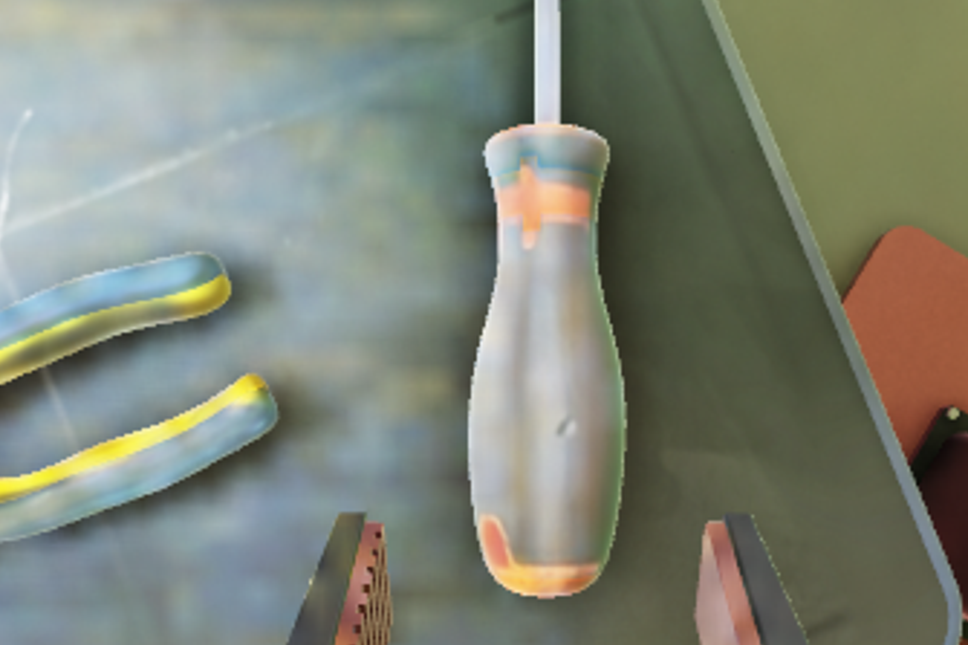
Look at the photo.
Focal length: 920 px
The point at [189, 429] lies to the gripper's left.
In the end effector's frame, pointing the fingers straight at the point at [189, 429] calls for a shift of 84mm left and 14mm down.
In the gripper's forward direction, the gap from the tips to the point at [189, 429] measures 65mm.
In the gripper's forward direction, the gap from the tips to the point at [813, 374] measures 87mm.
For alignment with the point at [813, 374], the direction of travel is right.
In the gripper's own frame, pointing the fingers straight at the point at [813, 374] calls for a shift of 72mm right and 12mm down.
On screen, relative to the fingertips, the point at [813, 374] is higher.
